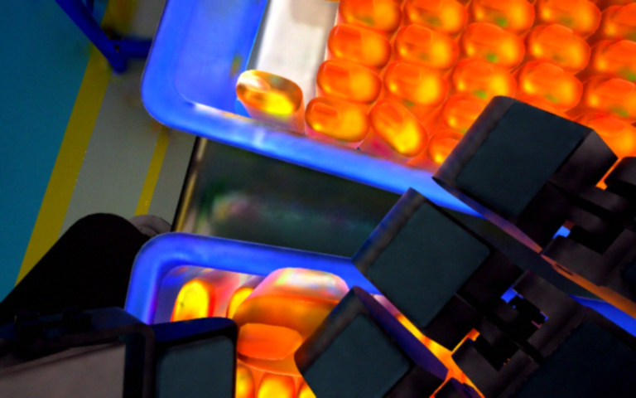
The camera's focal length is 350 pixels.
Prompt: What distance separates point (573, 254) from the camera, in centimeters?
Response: 7.2 centimeters

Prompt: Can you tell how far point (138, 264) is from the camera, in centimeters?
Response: 20.6 centimeters

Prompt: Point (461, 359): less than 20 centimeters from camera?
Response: yes

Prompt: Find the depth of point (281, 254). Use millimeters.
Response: 207 millimeters

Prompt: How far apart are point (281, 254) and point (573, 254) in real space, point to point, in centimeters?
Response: 15.5 centimeters

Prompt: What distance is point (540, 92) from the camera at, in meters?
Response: 0.217 meters

